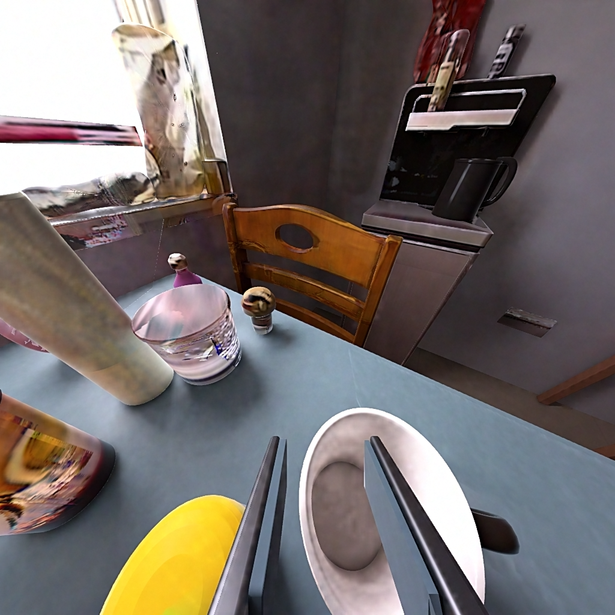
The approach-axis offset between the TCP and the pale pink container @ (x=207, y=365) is 0.139 m.
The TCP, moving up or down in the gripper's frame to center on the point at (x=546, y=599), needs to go 0.143 m down.
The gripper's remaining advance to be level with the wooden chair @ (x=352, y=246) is 0.264 m.
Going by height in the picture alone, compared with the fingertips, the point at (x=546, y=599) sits lower.
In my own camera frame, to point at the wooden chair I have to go up.
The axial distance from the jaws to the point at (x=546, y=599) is 0.050 m.
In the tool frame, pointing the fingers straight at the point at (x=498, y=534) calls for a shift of 0.083 m right and 0.041 m down.
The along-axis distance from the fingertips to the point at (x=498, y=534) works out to 0.007 m.
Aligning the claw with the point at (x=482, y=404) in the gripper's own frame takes 0.216 m right and 0.059 m down.
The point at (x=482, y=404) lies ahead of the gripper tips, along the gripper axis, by 0.154 m.
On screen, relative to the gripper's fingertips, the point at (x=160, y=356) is higher.
